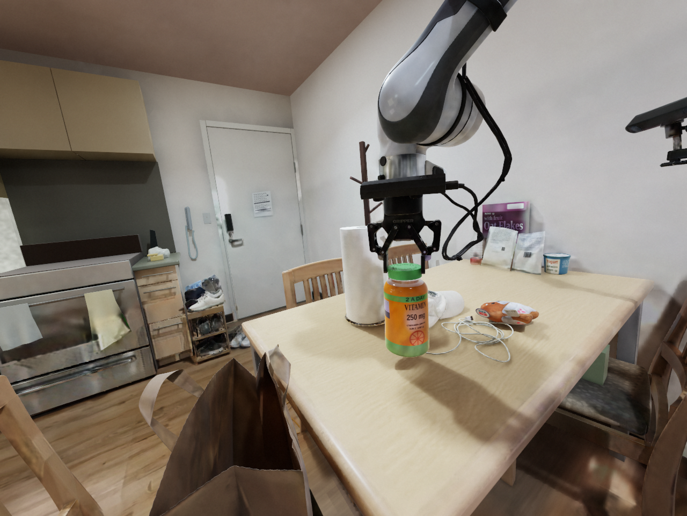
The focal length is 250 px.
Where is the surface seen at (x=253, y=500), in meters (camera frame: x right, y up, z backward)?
(-0.108, -0.290, -0.305)

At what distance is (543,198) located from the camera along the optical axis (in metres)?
1.186

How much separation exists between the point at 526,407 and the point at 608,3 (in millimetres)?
1446

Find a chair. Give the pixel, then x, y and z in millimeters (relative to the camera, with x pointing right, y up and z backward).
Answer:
(38, 454), at (-599, -387, -501)

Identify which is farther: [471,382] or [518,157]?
[518,157]

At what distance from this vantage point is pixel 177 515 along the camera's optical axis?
26.4 cm

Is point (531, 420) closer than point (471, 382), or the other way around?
point (531, 420)

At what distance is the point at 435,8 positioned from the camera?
1.443 m

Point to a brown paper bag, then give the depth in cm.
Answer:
(235, 448), 57.1 cm

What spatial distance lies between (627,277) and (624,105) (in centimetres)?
65.0

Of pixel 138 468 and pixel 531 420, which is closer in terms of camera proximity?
pixel 531 420

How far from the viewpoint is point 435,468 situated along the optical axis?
0.336 m

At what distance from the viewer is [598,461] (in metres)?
1.057

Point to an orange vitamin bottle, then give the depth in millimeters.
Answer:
[406, 305], 499 millimeters

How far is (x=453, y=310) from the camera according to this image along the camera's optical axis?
0.781 meters

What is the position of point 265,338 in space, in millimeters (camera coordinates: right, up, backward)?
(-226, -234, -742)

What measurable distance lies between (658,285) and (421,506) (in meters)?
1.280

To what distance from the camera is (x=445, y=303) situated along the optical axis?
0.778 m

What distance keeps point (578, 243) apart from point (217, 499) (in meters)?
1.471

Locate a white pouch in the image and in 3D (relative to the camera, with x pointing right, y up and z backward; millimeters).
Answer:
(506,241), at (781, 78, -1215)

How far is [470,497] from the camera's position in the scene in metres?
0.304
